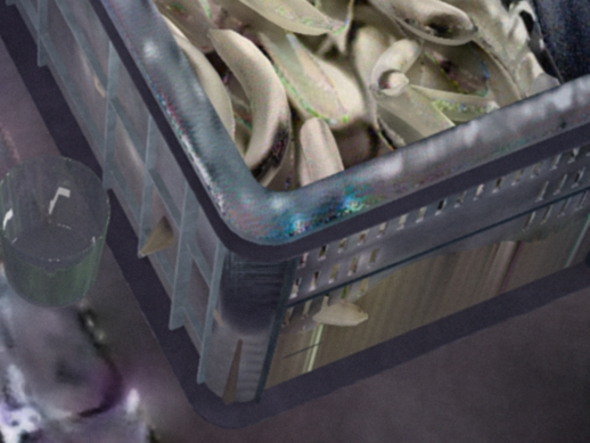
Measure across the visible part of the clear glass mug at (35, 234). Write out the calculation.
Physical size ≈ 10.1 cm
Edge pixels: (10, 283), (75, 160)
Apparent size = √((75 − 10)² + (283 − 160)²) = 139 px
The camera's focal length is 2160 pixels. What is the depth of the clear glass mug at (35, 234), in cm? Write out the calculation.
Distance = focal length × physical size ÷ apparent size = 2160 × 10.1 ÷ 139 = 156.9 cm
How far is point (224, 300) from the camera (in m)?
1.363
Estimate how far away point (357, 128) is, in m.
1.471
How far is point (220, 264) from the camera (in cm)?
133.6
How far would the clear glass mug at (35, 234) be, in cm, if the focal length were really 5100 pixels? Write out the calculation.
Distance = focal length × physical size ÷ apparent size = 5100 × 10.1 ÷ 139 = 370.6 cm
